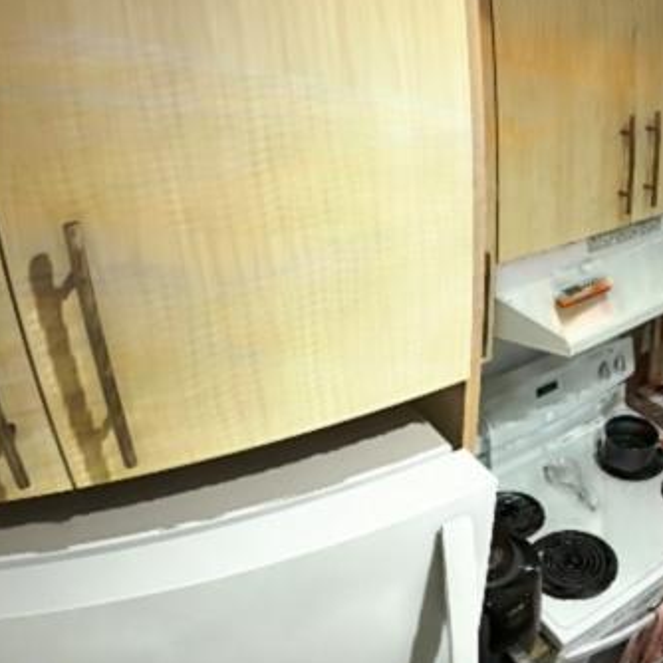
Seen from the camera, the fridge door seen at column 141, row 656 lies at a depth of 0.51 m.
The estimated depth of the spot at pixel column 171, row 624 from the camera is 0.50 m.
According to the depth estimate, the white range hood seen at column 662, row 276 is 1.17 m from the camera.
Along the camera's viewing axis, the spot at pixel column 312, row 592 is 0.54 m out.
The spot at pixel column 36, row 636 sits 0.46 m from the camera.
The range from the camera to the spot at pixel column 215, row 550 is 0.52 m.
